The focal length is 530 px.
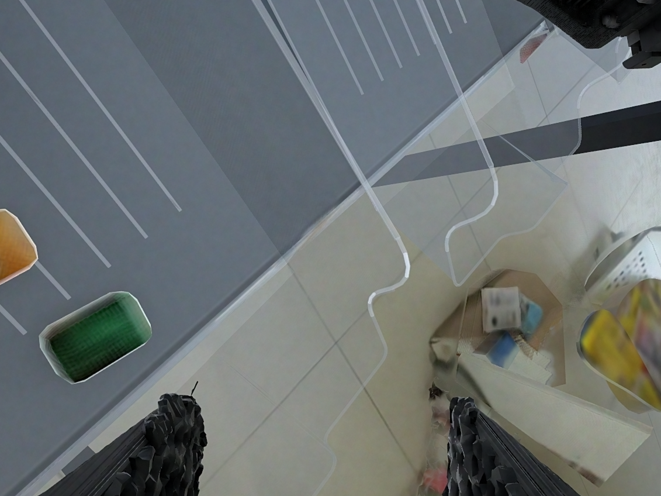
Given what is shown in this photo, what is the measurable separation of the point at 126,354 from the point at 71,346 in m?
0.021

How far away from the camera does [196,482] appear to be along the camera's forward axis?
3.69 inches

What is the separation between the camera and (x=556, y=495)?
0.062 meters

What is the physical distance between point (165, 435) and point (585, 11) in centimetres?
28.3

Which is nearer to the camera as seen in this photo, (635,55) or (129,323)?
(129,323)

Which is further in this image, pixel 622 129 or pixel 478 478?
pixel 622 129

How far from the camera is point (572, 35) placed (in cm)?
27.4

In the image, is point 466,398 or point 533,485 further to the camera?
point 466,398

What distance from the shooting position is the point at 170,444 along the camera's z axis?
3.13 inches

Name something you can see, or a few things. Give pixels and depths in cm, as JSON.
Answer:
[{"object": "green block", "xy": [103, 320], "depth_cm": 20.3}]

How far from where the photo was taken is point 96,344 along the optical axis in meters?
0.201

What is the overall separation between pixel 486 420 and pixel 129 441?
0.175 feet

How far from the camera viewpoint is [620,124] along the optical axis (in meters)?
0.779

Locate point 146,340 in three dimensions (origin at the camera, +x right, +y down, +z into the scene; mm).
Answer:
(-74, 37, 214)

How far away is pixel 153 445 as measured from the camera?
74 millimetres

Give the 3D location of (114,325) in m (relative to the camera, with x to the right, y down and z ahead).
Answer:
(-0.083, 0.030, 0.205)

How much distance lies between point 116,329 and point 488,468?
0.169 meters

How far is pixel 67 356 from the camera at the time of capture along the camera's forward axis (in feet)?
0.640
